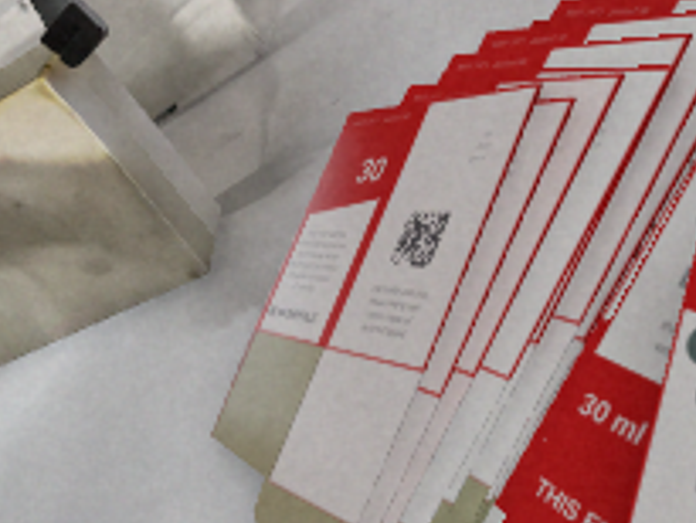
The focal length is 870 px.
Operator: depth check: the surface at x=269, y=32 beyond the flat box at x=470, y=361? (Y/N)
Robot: Y
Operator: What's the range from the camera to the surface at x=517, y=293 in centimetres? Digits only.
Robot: 27.4
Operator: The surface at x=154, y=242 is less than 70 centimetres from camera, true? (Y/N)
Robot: Y
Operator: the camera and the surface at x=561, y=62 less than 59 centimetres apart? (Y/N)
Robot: Y
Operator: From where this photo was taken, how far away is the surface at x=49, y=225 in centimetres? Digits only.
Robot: 44.0
